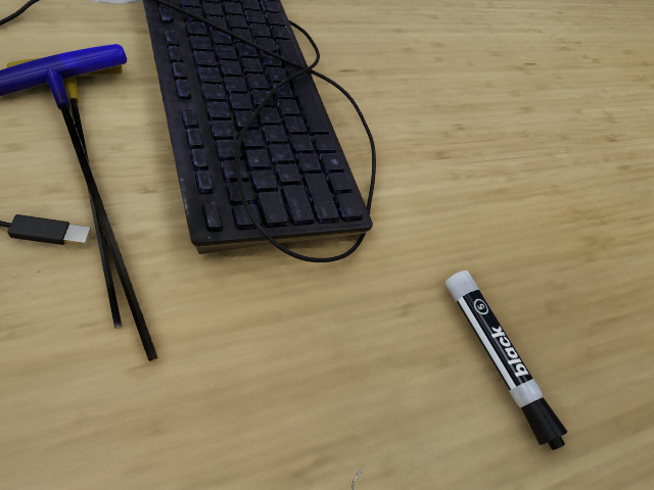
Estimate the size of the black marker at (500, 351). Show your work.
Real span ≈ 9.3 cm
Endpoints: (454, 274), (531, 402)
Span in pixels = √((531 - 454)² + (402 - 274)²) = 149 px
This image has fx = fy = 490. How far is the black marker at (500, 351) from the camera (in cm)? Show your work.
Depth = focal length · real span / span in pixels = 490 · 9.3 / 149 = 30.6 cm
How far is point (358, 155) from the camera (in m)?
0.40
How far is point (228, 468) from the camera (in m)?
0.26
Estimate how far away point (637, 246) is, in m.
0.42
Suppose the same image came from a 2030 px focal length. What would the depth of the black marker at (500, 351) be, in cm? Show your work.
Depth = focal length · real span / span in pixels = 2030 · 9.3 / 149 = 126.7 cm
